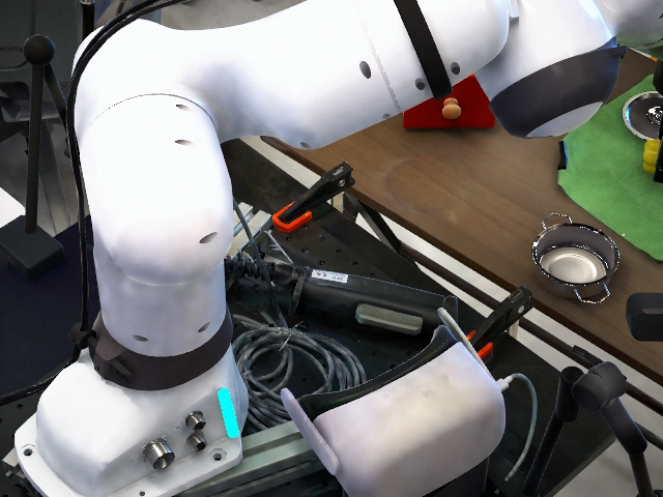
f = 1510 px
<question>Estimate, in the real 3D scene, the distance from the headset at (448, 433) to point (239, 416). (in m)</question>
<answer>It's about 0.21 m.</answer>
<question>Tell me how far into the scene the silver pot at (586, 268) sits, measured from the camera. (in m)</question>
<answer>About 1.75 m from the camera.</answer>
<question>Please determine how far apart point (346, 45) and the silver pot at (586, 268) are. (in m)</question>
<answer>My estimate is 0.70 m.</answer>
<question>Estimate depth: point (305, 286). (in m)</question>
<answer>About 1.55 m.</answer>
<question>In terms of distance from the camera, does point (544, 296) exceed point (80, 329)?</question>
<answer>yes</answer>
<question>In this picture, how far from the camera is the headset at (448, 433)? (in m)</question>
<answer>Around 1.31 m.</answer>
